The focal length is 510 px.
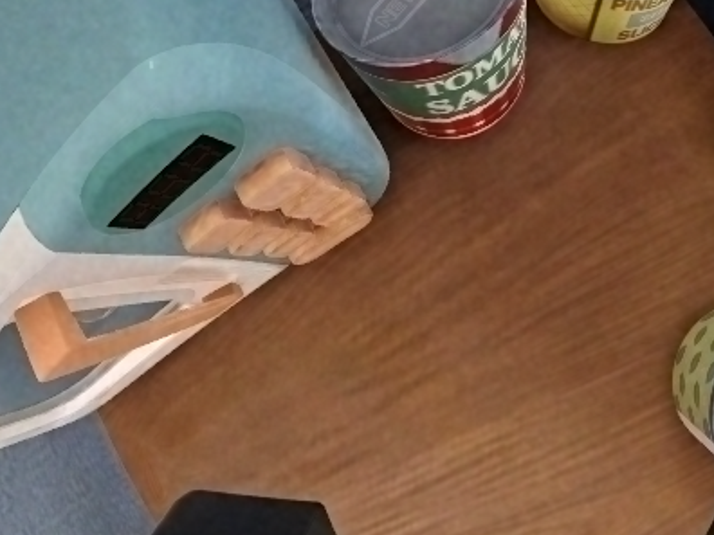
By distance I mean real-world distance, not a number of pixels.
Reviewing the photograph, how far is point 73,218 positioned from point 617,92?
0.203 m

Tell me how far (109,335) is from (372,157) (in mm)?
93

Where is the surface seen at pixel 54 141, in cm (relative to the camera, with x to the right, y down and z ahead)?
(-6.3, -2.7, 9.2)

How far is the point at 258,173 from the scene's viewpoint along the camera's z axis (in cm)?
12.1

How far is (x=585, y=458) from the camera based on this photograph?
19.0 cm

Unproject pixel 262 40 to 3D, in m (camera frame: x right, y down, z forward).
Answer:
(-0.023, -0.049, 0.103)

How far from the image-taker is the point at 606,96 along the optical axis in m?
0.191

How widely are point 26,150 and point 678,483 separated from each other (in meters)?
0.257

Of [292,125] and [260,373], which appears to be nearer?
[292,125]

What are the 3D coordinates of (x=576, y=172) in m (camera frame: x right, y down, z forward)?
(0.089, -0.042, 0.195)

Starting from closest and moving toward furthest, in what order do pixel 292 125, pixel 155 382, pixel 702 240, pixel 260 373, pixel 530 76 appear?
1. pixel 292 125
2. pixel 702 240
3. pixel 530 76
4. pixel 260 373
5. pixel 155 382

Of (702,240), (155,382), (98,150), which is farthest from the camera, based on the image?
(155,382)

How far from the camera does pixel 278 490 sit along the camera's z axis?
0.771ft

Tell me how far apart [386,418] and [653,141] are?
0.169 m

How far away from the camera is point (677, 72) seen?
7.14 inches

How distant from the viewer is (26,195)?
95mm

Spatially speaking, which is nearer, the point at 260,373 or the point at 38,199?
the point at 38,199

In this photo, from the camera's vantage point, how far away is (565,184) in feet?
0.644

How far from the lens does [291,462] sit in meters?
0.233

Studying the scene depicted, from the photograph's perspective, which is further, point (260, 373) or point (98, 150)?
point (260, 373)

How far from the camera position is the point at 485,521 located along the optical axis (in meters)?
0.203

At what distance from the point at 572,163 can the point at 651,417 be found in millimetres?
115
